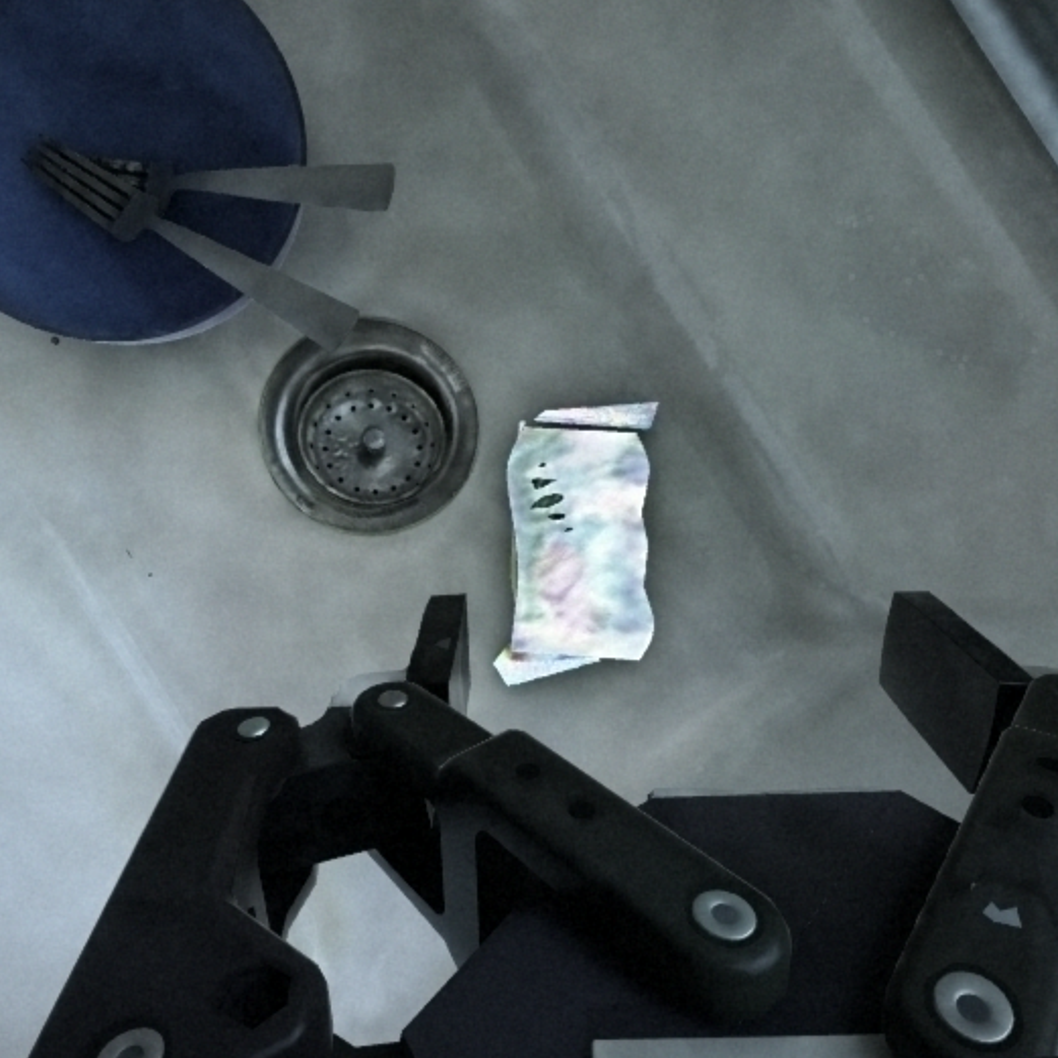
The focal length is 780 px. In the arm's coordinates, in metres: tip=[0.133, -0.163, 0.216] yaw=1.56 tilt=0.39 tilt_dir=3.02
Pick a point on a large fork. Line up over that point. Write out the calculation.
Large fork: pixel (279, 297)
Going straight down, the gripper lands at: (567, 593)
Offset right in the picture ≈ -0.126 m
Offset up in the picture ≈ 0.128 m
Picture right, in the arm's axes = (cos(yaw), sin(yaw)) = (cos(1.56), sin(1.56)) = (0.011, 1.000)
Picture up, in the arm's axes = (-sin(yaw), cos(yaw)) = (-1.000, 0.011)
Move = offset right × picture right + offset up × picture up = -0.126 × (0.011, 1.000) + 0.128 × (-1.000, 0.011) = (-0.129, -0.125) m
Target = tip + move = (0.133, -0.163) + (-0.129, -0.125) = (0.004, -0.288) m
Distance to move = √((-0.129)² + (-0.125)²) = 0.180 m
Lined up before the move (within 0.02 m)? 0.180 ≥ 0.02, so no
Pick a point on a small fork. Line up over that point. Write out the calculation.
Small fork: pixel (281, 185)
Going straight down, the gripper lands at: (567, 593)
Offset right in the picture ≈ -0.127 m
Offset up in the picture ≈ 0.180 m
Picture right, in the arm's axes = (cos(yaw), sin(yaw)) = (cos(1.56), sin(1.56)) = (0.011, 1.000)
Picture up, in the arm's axes = (-sin(yaw), cos(yaw)) = (-1.000, 0.011)
Move = offset right × picture right + offset up × picture up = -0.127 × (0.011, 1.000) + 0.180 × (-1.000, 0.011) = (-0.181, -0.125) m
Target = tip + move = (0.133, -0.163) + (-0.181, -0.125) = (-0.048, -0.288) m
Distance to move = √((-0.181)² + (-0.125)²) = 0.220 m
Lined up before the move (within 0.02 m)? 0.220 ≥ 0.02, so no
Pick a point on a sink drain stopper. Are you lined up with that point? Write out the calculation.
Sink drain stopper: pixel (368, 409)
Going straight down, the gripper lands at: (567, 593)
Offset right in the picture ≈ -0.107 m
Offset up in the picture ≈ 0.107 m
Picture right, in the arm's axes = (cos(yaw), sin(yaw)) = (cos(1.56), sin(1.56)) = (0.011, 1.000)
Picture up, in the arm's axes = (-sin(yaw), cos(yaw)) = (-1.000, 0.011)
Move = offset right × picture right + offset up × picture up = -0.107 × (0.011, 1.000) + 0.107 × (-1.000, 0.011) = (-0.108, -0.106) m
Target = tip + move = (0.133, -0.163) + (-0.108, -0.106) = (0.025, -0.269) m
Distance to move = √((-0.108)² + (-0.106)²) = 0.151 m
Lined up (within 0.02 m)? 0.151 ≥ 0.02, so no
